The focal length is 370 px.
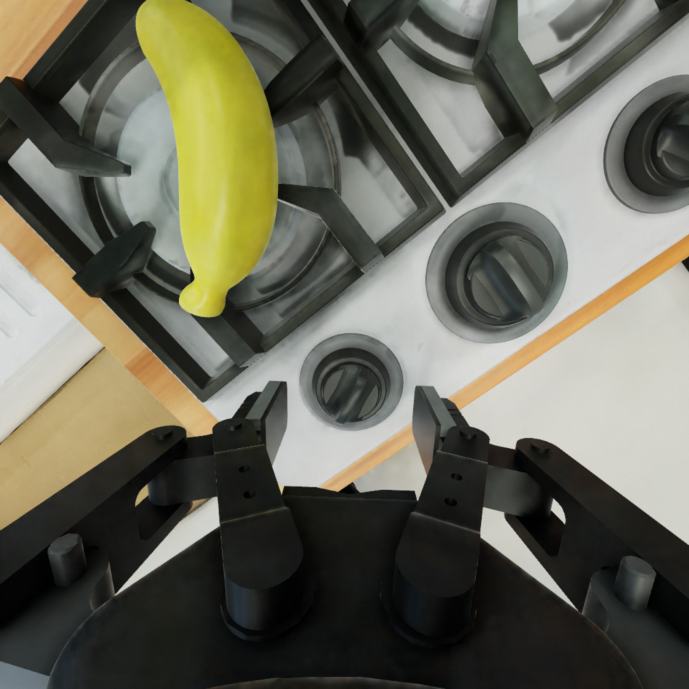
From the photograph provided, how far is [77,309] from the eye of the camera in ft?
0.603

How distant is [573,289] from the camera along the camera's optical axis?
0.160m

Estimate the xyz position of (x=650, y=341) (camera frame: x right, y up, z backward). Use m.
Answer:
(0.631, 0.006, -0.755)

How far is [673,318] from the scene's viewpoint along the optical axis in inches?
29.18

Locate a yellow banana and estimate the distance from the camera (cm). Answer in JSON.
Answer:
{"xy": [199, 86], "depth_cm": 9.9}

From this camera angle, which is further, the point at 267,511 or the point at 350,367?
the point at 350,367

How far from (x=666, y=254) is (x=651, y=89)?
0.071 m

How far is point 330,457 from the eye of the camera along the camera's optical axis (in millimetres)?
187

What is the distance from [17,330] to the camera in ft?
0.629

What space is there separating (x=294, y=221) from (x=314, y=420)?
9.3 centimetres

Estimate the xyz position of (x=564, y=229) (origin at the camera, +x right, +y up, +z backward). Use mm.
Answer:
(92, 48, -154)

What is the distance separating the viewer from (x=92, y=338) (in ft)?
0.838

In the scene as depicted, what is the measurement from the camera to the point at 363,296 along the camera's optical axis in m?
0.164

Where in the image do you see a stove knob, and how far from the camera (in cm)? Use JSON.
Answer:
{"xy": [345, 384], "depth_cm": 16.0}

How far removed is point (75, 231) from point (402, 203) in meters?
0.142

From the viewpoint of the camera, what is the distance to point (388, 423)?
0.181 metres

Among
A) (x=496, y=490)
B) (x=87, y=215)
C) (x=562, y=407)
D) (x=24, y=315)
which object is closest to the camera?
(x=496, y=490)

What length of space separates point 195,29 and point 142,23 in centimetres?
1.8

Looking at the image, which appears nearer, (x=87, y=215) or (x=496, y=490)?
(x=496, y=490)
